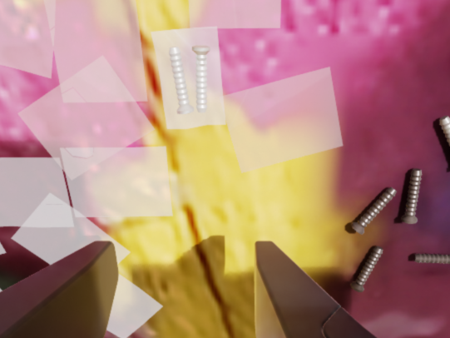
Operator: Tell me which of the clear screw packet at (181, 62) and the silver screw at (418, 257) is more distant from the lens.
Robot: The silver screw
Operator: how big is the clear screw packet at (181, 62) lengthwise
Robot: 2.3 centimeters
Operator: Estimate the clear screw packet at (181, 62)'s real width, not how big it looks in the image.
Robot: 1.5 centimeters
